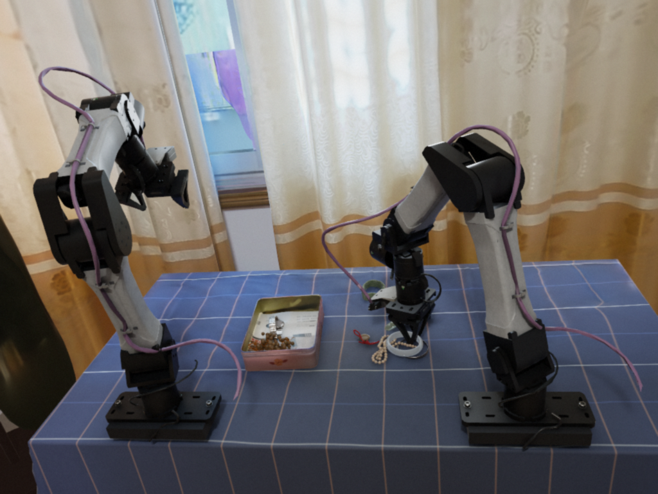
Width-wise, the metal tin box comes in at 164 mm.
